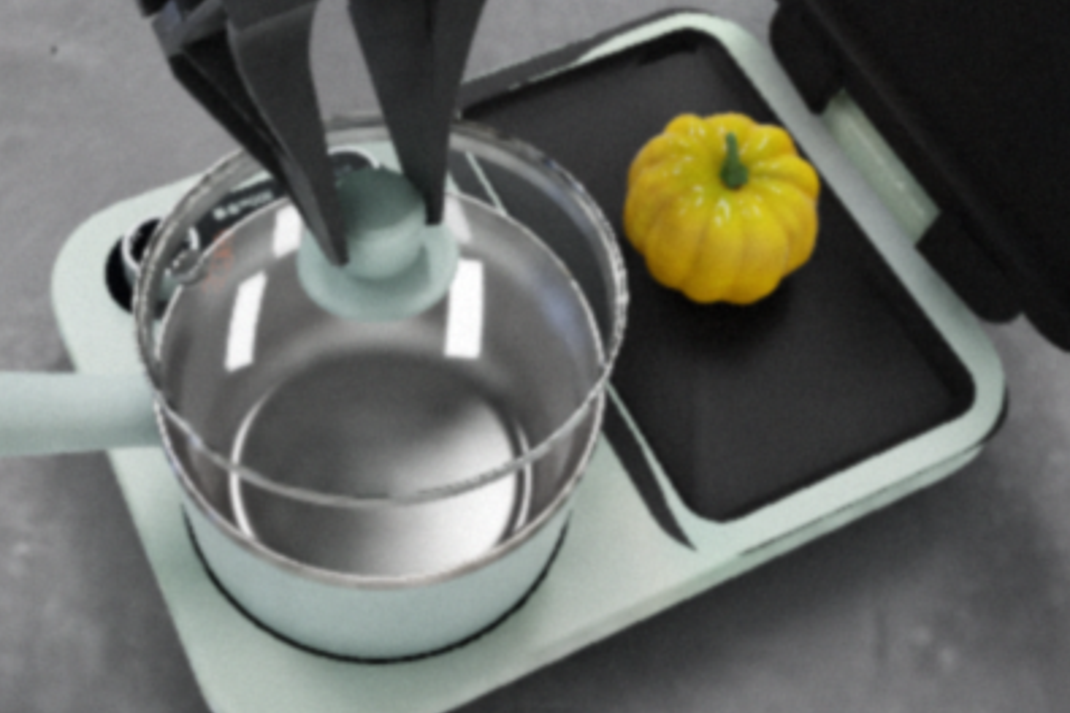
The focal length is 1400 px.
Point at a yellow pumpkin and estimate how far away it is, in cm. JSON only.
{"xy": [759, 204], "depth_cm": 57.5}
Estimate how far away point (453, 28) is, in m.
0.365
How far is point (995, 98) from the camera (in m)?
0.565
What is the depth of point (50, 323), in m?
0.655
